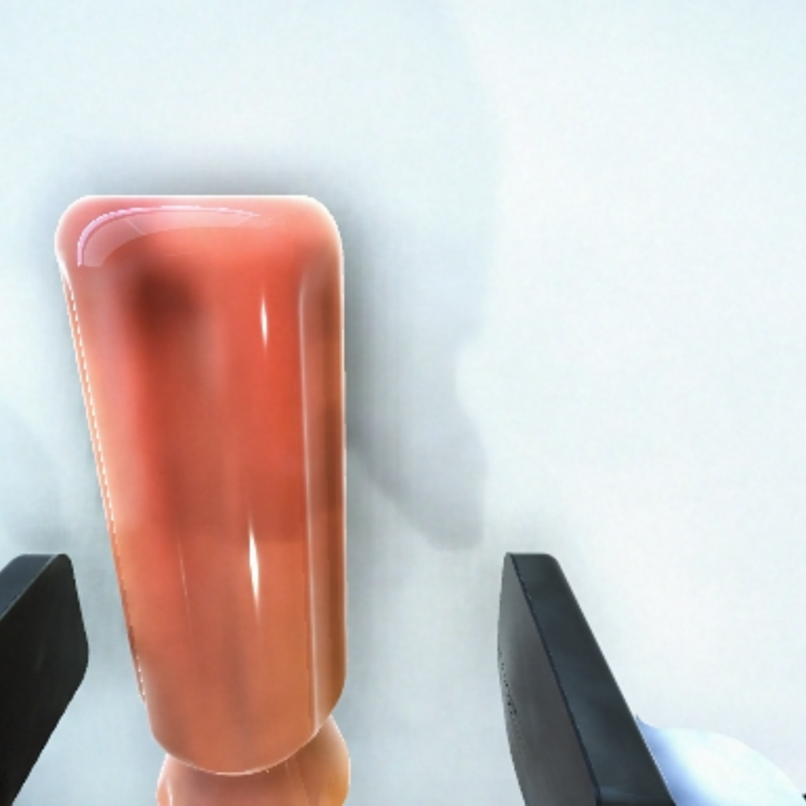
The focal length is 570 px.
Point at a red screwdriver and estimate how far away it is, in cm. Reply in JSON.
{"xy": [206, 511], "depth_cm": 6.0}
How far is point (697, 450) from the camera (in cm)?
9.0
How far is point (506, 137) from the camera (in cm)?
7.4
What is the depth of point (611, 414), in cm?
8.8
